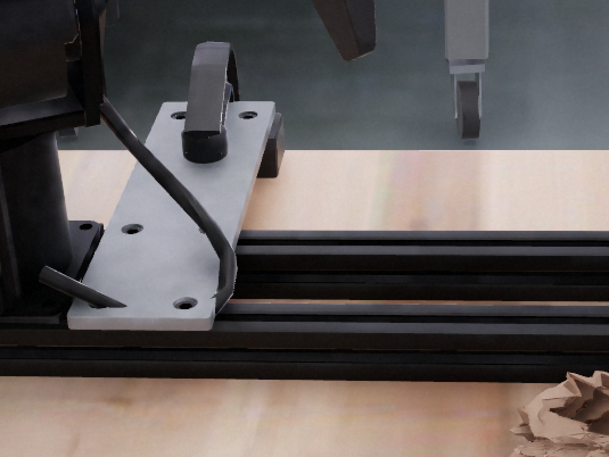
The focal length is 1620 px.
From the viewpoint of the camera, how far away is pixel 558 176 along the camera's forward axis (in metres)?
0.69

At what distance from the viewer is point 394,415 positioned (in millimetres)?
537

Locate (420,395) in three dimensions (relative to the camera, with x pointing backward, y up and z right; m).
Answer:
(-0.547, -0.056, 0.039)

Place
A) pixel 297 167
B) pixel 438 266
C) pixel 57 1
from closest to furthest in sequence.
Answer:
1. pixel 57 1
2. pixel 438 266
3. pixel 297 167

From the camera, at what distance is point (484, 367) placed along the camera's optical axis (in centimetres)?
54.7

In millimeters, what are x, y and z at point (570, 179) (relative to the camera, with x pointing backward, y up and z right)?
(-687, 21, 113)

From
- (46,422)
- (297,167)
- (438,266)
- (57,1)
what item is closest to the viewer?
(57,1)

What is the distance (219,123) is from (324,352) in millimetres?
134

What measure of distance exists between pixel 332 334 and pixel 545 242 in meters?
0.10

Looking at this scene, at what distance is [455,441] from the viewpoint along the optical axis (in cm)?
52.2

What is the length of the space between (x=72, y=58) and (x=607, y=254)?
204 millimetres

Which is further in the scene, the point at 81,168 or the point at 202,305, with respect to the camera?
the point at 81,168

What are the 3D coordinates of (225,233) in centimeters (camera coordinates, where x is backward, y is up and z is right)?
(-60.3, -0.2, -2.9)

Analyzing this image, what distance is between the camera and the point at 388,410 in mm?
539

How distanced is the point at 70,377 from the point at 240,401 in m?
0.06

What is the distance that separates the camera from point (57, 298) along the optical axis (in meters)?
0.57

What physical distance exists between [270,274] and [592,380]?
0.15 meters

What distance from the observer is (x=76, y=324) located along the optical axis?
1.821 feet

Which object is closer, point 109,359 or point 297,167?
point 109,359

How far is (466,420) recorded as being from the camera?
532mm

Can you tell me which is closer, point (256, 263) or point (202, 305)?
point (202, 305)

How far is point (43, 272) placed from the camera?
0.56 m

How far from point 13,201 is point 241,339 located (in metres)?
0.09
